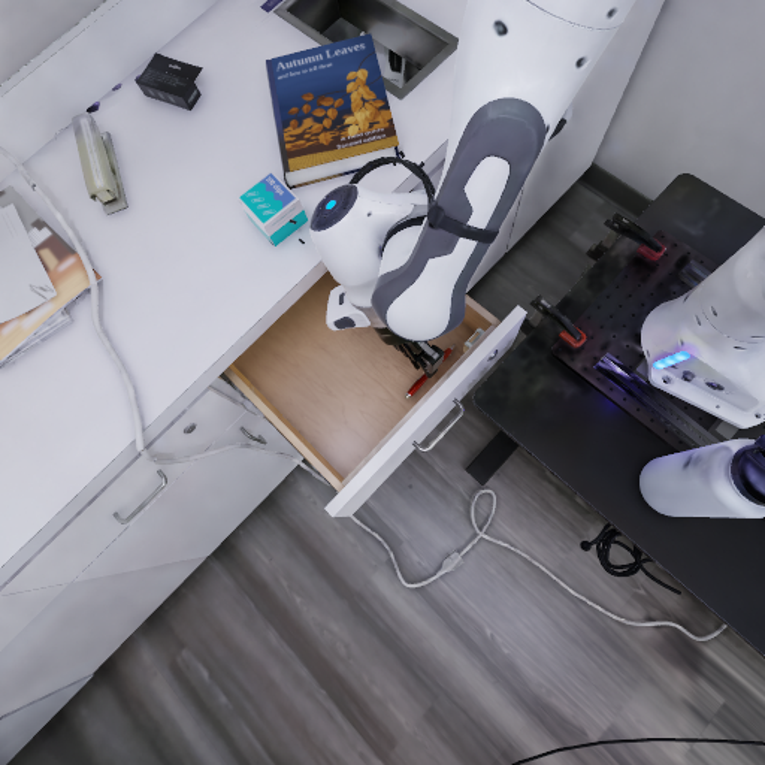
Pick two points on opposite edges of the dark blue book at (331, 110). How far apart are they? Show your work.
True span ≈ 19.1 cm
Endpoints: (275, 125), (386, 97)
Apparent span = sqrt((386 - 275)^2 + (125 - 97)^2) = 114 px
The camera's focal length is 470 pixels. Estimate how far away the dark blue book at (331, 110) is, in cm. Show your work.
Depth = focal length * true span / apparent span = 470 * 19.1 / 114 = 78.7 cm
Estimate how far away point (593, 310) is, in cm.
79.7
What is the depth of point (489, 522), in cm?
143.2
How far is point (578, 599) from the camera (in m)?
1.359
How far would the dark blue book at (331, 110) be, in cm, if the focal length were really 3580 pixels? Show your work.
Depth = focal length * true span / apparent span = 3580 * 19.1 / 114 = 599.8 cm
